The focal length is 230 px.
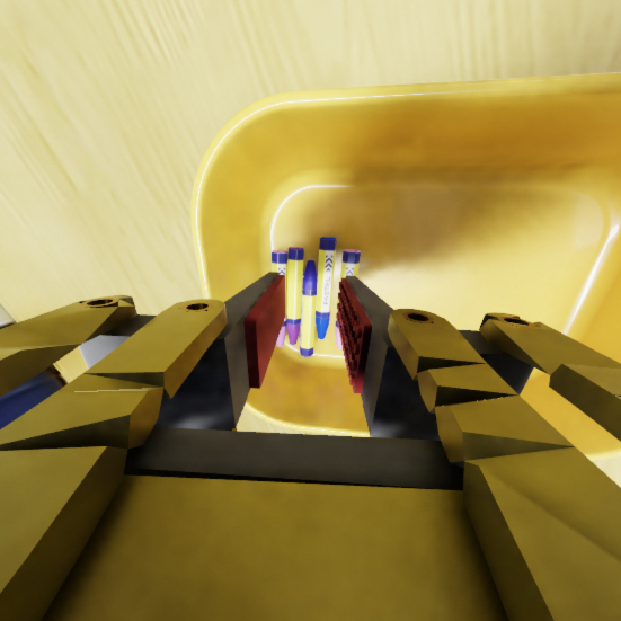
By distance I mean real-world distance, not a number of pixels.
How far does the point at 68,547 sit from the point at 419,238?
0.17 m

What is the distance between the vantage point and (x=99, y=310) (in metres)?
0.04

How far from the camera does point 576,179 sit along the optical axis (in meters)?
0.13

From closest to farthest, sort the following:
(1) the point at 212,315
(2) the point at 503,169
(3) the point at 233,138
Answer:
(1) the point at 212,315 < (3) the point at 233,138 < (2) the point at 503,169

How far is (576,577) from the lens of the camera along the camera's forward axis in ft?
0.04

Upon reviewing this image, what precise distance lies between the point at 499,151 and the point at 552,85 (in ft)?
0.14

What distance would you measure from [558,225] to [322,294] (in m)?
0.15

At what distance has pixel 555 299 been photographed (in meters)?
0.15

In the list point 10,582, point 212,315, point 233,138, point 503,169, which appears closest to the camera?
point 10,582

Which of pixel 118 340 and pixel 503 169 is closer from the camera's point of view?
pixel 118 340

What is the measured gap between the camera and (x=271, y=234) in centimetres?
16.2

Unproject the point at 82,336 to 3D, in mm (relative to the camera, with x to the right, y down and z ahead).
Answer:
(-38, 5, 38)

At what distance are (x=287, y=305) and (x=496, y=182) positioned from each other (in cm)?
14.7

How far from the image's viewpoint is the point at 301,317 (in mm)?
172

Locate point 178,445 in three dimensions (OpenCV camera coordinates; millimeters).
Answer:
(-13, 14, 22)

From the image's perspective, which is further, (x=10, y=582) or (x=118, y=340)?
(x=118, y=340)

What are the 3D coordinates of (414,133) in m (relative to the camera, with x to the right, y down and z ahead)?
(0.044, -0.074, 0.100)

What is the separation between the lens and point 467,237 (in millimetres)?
146

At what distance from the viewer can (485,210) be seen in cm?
14.0

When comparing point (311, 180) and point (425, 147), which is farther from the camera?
point (311, 180)

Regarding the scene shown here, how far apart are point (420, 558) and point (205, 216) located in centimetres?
12.3

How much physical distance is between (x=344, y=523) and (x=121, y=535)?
16mm

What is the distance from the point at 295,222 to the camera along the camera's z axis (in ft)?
0.52
